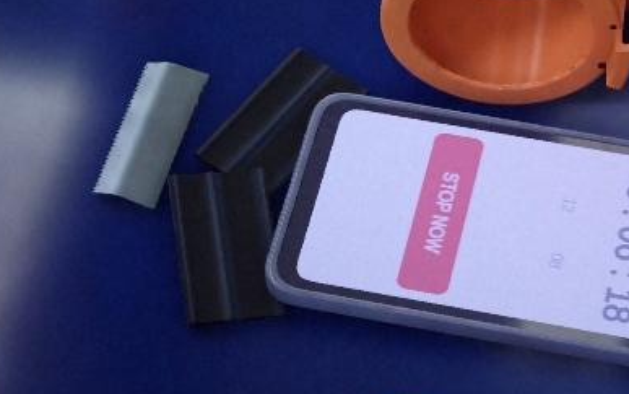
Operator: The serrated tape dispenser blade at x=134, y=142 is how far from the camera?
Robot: Depth: 74.5 cm.
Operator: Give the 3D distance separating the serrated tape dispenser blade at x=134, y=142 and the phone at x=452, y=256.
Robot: approx 11.0 cm
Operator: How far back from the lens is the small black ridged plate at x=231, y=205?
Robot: 72.9 cm, roughly.
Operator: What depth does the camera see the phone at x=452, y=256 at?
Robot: I'd estimate 70.9 cm.
